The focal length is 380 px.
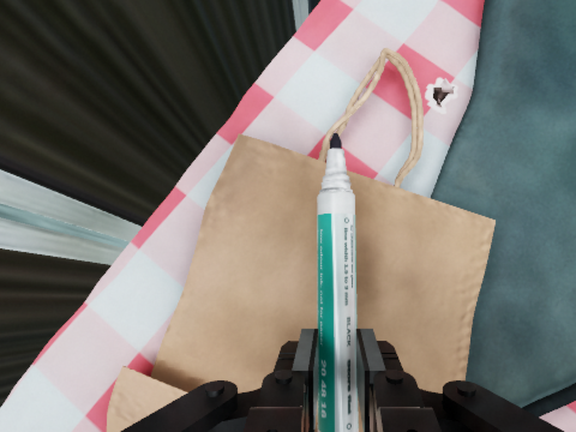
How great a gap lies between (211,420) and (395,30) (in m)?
0.245

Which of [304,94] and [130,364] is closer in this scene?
[130,364]

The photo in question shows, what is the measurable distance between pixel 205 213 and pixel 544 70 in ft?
0.686

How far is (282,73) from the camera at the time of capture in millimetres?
245

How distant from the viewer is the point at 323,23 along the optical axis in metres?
0.250

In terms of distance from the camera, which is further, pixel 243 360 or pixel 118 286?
pixel 118 286

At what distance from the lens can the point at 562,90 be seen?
0.202 metres

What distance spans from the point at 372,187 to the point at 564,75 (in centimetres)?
13.1

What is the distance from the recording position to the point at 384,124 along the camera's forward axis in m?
0.230

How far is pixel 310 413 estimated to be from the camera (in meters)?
0.116

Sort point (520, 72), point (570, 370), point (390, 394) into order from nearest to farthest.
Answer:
point (390, 394) < point (570, 370) < point (520, 72)

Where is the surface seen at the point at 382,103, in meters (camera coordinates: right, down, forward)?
(0.059, -0.071, 0.233)

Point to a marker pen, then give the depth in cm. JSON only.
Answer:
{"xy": [341, 294], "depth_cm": 14.4}

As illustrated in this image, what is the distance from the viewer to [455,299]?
187 mm

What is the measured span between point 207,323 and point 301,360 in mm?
99

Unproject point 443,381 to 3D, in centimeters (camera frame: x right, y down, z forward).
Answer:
(7.8, 8.3, 18.2)

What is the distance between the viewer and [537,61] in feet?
0.681

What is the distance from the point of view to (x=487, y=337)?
0.626ft
